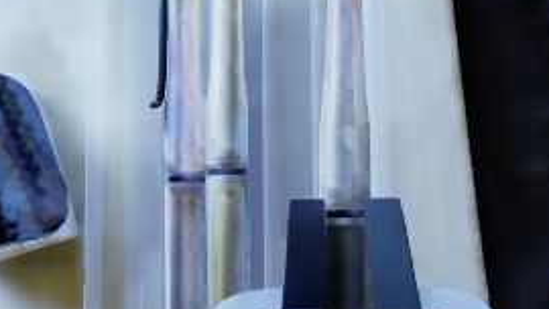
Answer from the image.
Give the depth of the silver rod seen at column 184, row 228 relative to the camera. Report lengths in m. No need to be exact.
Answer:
0.18
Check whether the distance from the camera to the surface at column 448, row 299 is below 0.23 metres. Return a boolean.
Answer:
true
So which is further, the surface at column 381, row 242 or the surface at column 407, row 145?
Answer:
surface at column 407, row 145
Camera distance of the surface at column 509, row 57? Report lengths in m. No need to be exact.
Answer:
0.21
